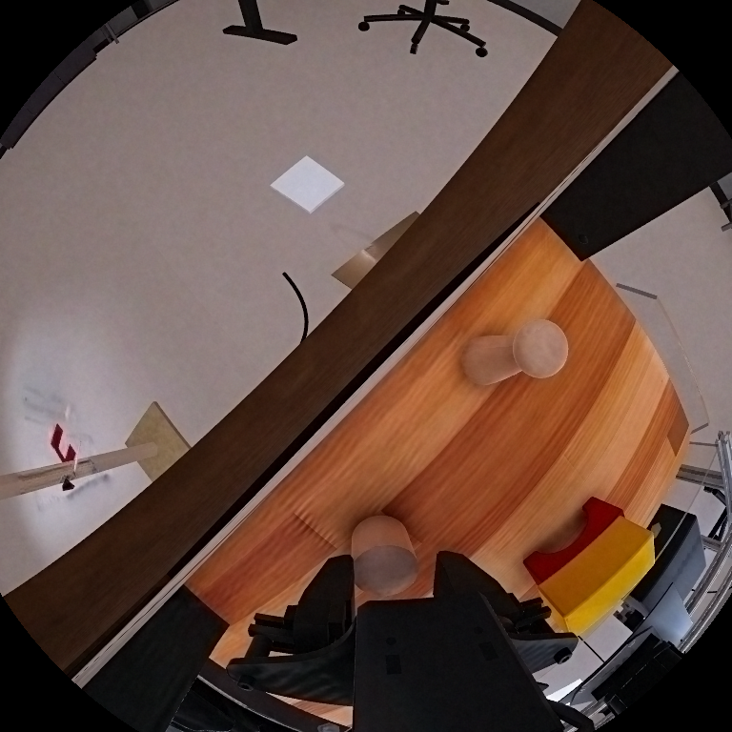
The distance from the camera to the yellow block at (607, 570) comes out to 8.2cm.
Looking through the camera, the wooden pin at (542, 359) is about 8.1cm away.
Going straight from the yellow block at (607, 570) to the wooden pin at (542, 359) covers 11.3cm.
